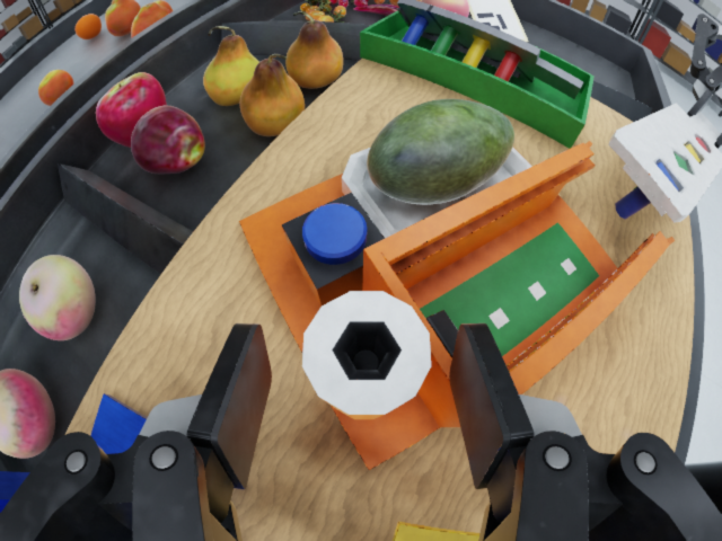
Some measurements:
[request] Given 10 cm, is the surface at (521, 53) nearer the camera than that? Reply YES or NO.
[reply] NO
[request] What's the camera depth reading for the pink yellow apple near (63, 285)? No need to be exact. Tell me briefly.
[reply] 22 cm or so.
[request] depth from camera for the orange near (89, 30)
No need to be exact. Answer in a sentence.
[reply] It's about 56 cm away.
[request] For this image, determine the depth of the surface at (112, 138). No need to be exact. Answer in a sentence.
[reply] It's about 33 cm away.
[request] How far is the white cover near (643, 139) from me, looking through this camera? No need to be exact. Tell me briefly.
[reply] 15 cm, roughly.
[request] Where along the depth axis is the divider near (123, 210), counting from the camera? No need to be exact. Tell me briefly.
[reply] Looks like 27 cm.
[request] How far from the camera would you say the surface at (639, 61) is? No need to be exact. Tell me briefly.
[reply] Approximately 45 cm.
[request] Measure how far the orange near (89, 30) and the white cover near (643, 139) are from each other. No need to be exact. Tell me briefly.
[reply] Approximately 113 cm.
